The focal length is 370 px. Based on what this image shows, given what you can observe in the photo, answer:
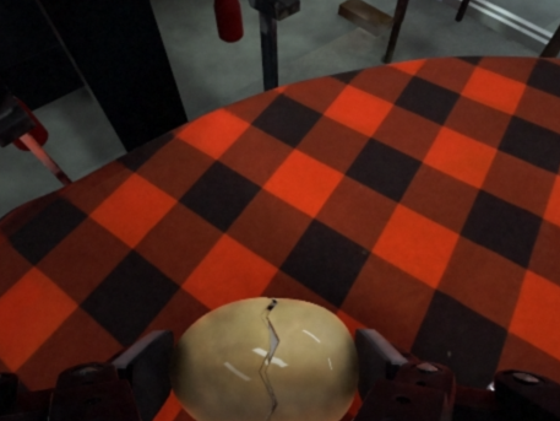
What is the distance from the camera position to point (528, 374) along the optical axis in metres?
0.08

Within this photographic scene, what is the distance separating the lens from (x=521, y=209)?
0.24 metres

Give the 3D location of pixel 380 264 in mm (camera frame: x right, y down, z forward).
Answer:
(59, 31, 220)

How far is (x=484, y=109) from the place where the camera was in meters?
0.28

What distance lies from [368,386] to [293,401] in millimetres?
23

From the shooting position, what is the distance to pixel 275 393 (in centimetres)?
11.0

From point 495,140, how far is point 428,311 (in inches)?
5.65

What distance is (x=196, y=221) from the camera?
0.23m

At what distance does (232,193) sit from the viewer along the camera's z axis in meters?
0.25

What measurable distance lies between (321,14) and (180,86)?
72.6 centimetres

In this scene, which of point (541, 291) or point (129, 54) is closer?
point (541, 291)

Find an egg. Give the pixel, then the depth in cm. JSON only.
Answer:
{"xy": [222, 397], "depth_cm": 11.2}

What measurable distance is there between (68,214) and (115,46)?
163mm

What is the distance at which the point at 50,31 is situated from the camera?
749 mm

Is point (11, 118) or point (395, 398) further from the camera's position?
point (11, 118)

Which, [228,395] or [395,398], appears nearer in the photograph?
[395,398]

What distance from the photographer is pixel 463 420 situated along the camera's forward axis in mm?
81

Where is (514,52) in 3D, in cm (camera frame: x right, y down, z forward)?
(93.8, -63.6, 144.3)
